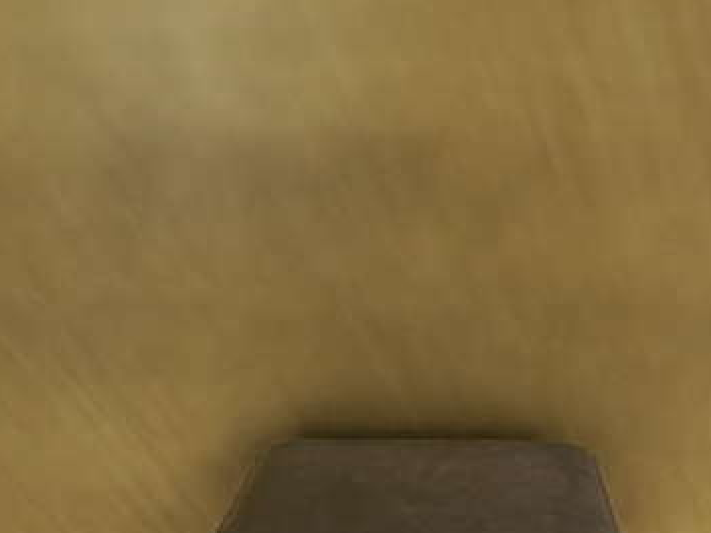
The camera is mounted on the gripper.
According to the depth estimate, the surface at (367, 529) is 6.8 centimetres from the camera.
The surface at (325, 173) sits 8.1 centimetres from the camera.
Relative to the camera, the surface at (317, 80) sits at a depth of 7.7 centimetres.
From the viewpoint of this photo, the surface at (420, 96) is 7.6 centimetres away.
